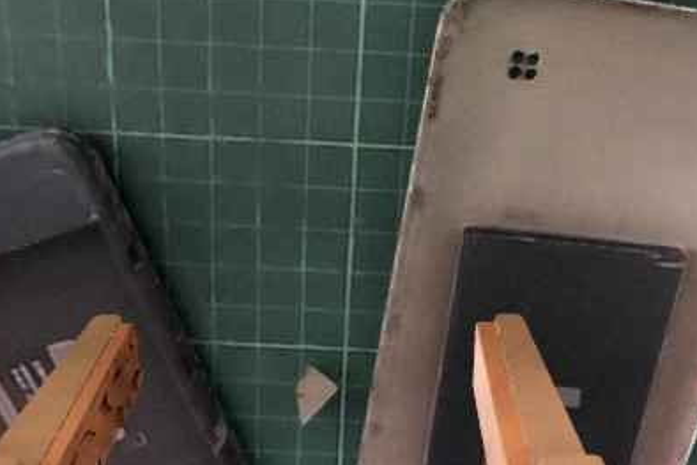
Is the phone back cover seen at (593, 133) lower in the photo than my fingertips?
No.
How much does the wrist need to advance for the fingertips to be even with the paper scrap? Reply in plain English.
The forward offset of the paper scrap from the gripper's fingertips along the approach axis is 4.4 cm.
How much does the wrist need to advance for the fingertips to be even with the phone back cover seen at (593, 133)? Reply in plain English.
The axial distance from the jaws to the phone back cover seen at (593, 133) is 4.5 cm.
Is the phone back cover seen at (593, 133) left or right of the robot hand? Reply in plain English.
For alignment with the phone back cover seen at (593, 133), the direction of travel is right.
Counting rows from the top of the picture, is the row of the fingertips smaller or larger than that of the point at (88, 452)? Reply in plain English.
The row number is smaller for the fingertips.
